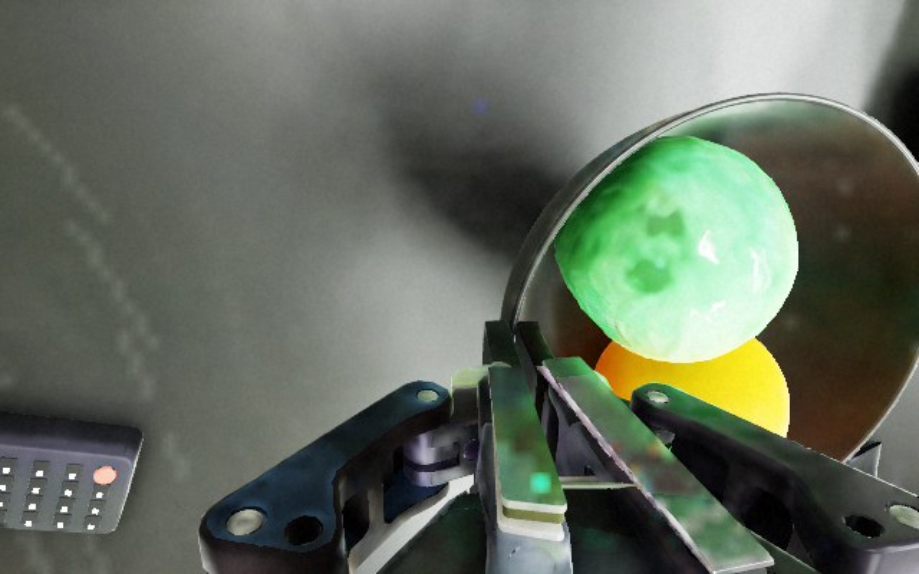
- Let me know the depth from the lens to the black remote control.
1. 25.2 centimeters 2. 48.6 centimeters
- 1
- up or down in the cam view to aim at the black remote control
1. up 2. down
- 2
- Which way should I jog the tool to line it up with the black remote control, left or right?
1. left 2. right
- 1
